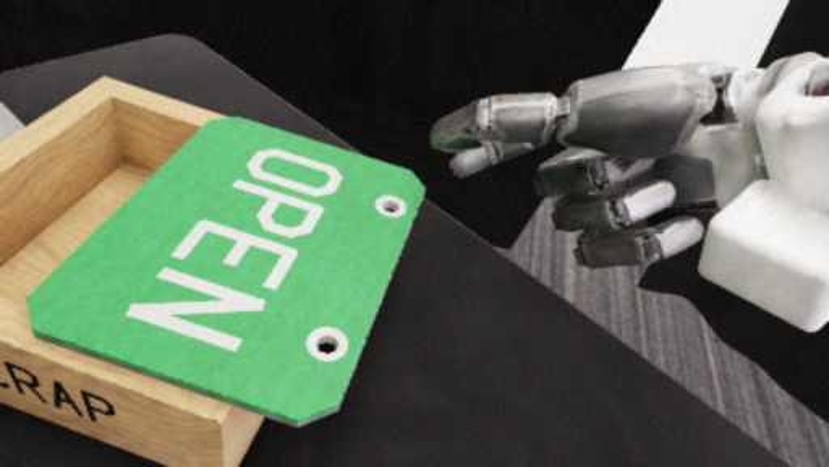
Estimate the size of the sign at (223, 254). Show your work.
True size ~ 13.2 cm
Opposite edges: (110, 215), (378, 307)
Size in the image = sqrt((378 - 110)**2 + (307 - 215)**2) = 283 px
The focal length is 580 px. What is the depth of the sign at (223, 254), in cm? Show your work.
Depth = focal length * true size / size in the image = 580 * 13.2 / 283 = 27.1 cm
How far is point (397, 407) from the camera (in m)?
0.30
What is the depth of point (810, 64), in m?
0.24
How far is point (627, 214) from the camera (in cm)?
28.5
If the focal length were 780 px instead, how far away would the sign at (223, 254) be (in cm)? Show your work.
Depth = focal length * true size / size in the image = 780 * 13.2 / 283 = 36.4 cm
